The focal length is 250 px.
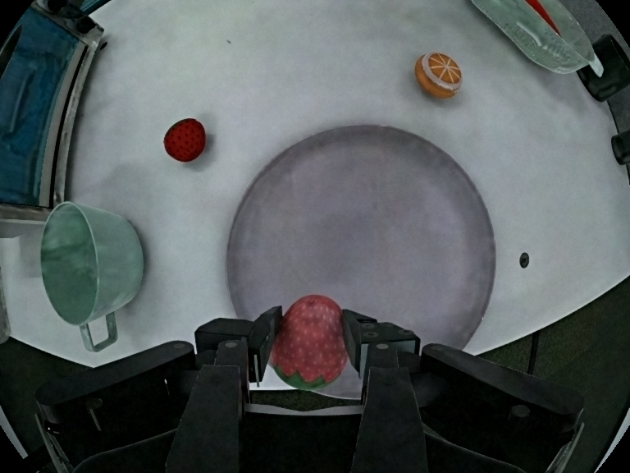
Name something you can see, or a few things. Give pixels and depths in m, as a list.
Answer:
- red berry (184, 135): 0.205 m
- strawberry (316, 363): 0.126 m
- green cup (85, 246): 0.233 m

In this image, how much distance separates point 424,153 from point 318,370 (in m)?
0.22

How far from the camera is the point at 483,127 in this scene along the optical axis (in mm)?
237

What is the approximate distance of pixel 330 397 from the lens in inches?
31.82

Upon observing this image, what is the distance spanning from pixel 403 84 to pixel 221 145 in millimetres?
212

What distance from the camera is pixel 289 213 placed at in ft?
0.77

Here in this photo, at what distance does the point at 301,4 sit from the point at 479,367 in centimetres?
40.9

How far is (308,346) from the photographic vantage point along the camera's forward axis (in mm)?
128

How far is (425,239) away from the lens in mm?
232

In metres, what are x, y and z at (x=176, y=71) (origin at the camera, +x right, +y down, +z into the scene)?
(-0.180, -0.215, 0.245)

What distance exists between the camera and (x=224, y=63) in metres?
0.24

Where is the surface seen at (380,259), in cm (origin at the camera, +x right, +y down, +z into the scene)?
(6.2, 2.1, 23.3)

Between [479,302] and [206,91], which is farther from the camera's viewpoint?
[206,91]

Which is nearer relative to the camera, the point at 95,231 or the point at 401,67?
the point at 95,231

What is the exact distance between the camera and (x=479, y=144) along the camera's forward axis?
0.24 meters

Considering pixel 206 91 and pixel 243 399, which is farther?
pixel 206 91

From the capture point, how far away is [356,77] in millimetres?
241

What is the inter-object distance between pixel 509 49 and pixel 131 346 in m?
0.70
